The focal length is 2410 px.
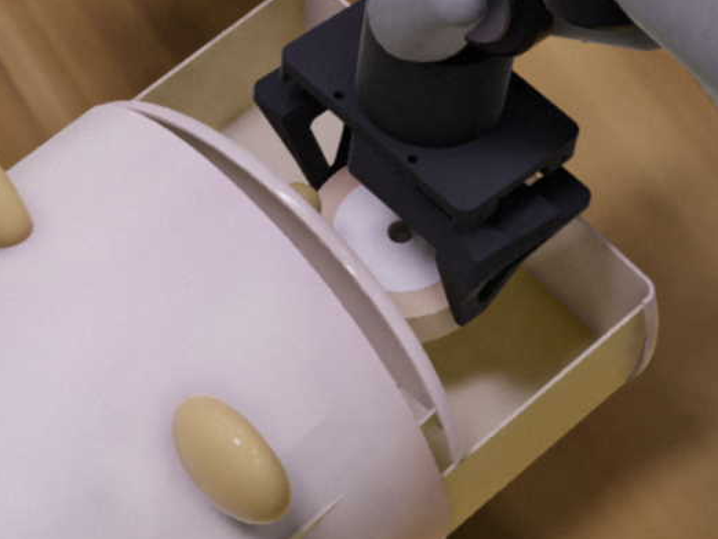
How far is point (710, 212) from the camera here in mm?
1172

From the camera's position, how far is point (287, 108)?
0.934 metres

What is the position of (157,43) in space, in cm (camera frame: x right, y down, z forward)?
(-10.3, -11.5, 123.1)

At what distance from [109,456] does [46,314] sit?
0.191 ft

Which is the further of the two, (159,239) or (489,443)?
(489,443)

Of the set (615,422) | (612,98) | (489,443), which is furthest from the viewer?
(612,98)

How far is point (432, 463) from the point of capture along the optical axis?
91.4 cm

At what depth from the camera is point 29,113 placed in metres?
1.211

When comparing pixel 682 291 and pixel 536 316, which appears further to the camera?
pixel 682 291

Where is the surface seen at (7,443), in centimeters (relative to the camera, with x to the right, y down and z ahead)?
(-12.3, 6.1, 84.7)

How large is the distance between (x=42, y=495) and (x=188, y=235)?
111mm

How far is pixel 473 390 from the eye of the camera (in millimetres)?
1025

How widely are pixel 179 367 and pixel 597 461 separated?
0.303 meters

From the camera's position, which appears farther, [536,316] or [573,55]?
[573,55]

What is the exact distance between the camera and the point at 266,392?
0.872 metres

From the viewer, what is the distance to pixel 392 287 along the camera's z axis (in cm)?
96.0

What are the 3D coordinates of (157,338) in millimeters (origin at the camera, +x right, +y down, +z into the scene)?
(-72, 25, 866)

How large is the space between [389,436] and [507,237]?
0.282 feet

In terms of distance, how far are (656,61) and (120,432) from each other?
46.2cm

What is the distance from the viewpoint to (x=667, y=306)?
1.146 metres

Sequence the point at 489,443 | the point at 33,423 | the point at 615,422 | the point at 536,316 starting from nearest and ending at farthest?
1. the point at 33,423
2. the point at 489,443
3. the point at 536,316
4. the point at 615,422

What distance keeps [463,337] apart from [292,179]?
0.354ft

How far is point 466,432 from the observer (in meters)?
1.016
